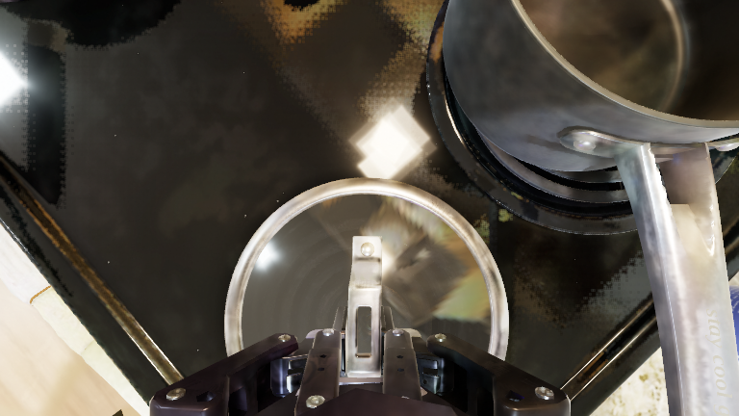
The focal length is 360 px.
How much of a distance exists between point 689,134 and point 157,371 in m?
0.320

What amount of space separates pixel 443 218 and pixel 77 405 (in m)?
1.451

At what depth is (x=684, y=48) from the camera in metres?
0.244

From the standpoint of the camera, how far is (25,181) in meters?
0.259

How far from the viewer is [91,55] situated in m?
0.266

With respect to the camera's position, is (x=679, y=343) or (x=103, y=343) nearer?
(x=679, y=343)

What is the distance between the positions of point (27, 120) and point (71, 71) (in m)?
0.048

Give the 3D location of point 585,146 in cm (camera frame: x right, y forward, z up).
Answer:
(9.9, 16.5, 2.8)

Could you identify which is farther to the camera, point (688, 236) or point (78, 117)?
point (78, 117)

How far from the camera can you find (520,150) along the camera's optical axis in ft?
0.726

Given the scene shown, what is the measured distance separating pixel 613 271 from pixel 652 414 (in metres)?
0.148

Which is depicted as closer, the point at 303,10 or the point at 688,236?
the point at 688,236

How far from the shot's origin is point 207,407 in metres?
0.107

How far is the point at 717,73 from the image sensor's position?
0.720 feet

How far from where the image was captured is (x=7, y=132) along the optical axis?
0.262 meters

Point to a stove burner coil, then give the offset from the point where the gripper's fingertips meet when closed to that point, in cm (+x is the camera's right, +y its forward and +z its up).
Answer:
[553, 188], offset (12.9, 4.1, 7.9)

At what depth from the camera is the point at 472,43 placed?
18.2 cm

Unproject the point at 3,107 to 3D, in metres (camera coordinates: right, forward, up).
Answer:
(-0.269, 0.263, 0.074)
